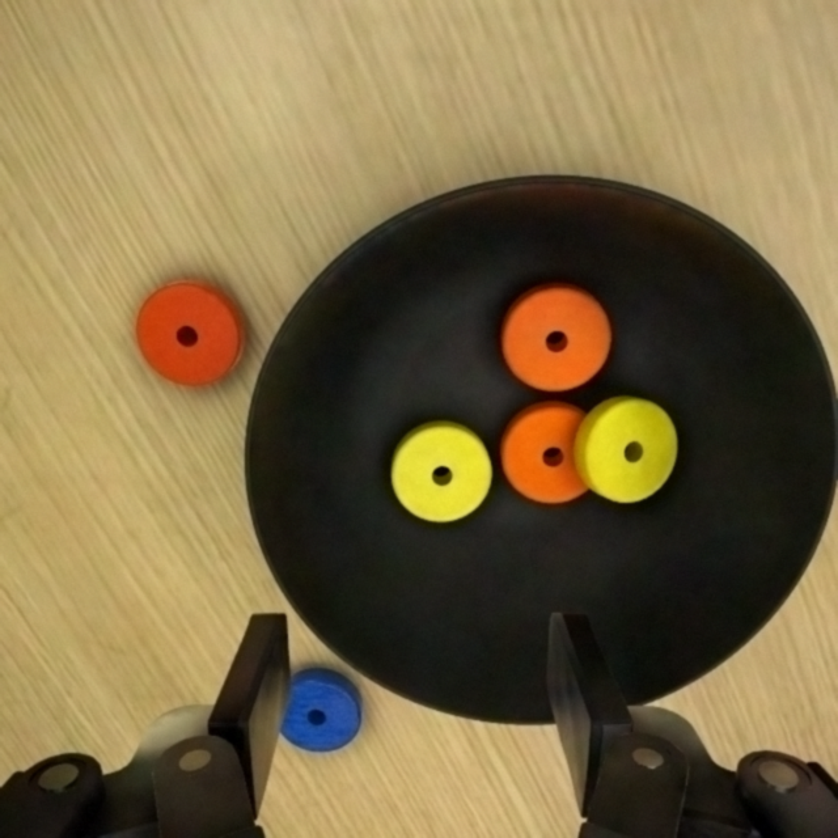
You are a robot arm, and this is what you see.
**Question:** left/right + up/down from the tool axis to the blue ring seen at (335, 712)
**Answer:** left: 3.5 centimeters and down: 11.9 centimeters

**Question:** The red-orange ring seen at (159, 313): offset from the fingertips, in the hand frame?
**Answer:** left: 9.2 centimeters, up: 5.0 centimeters and forward: 12.0 centimeters

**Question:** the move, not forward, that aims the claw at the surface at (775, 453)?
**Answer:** right: 11.3 centimeters and up: 1.2 centimeters

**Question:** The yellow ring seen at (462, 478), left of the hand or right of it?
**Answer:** right

